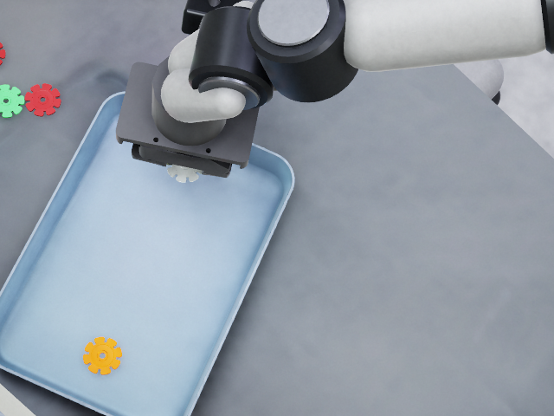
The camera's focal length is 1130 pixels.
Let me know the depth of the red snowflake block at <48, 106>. ~102.3 cm
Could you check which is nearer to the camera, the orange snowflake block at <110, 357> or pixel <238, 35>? Pixel <238, 35>
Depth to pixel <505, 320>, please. ~100.3 cm
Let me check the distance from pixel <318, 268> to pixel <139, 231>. ~16.0 cm
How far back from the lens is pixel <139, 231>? ~99.2 cm
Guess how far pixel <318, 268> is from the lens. ~100.1 cm
